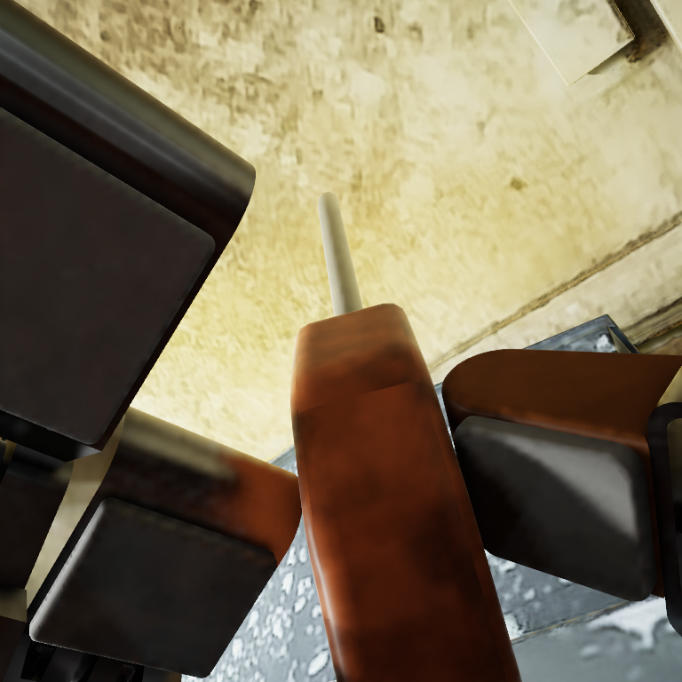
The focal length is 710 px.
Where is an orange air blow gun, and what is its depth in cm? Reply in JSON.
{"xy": [429, 583], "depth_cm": 8.2}
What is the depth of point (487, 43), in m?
0.467
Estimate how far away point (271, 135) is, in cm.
51.6
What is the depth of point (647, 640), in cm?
18.0
